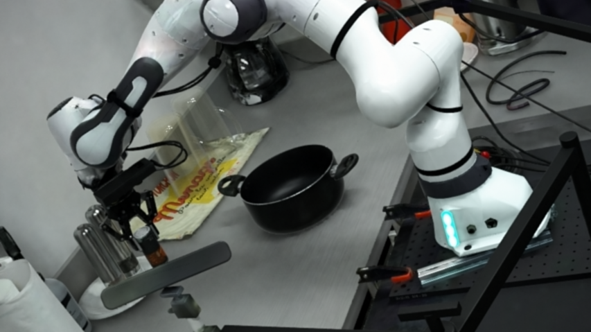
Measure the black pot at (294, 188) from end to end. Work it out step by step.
Physical span ≈ 28.4 cm
Edges: (248, 210), (357, 162)
Apparent span = √((357 − 248)² + (210 − 162)²) = 119 px
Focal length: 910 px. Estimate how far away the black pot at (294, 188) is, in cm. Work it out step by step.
Distance from the camera = focal length × physical span / apparent span = 910 × 28.4 / 119 = 217.2 cm
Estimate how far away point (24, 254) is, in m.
2.11
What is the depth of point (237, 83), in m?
2.97
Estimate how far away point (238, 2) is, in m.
1.55
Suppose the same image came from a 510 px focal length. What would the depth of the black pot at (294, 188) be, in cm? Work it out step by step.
Distance from the camera = focal length × physical span / apparent span = 510 × 28.4 / 119 = 121.7 cm
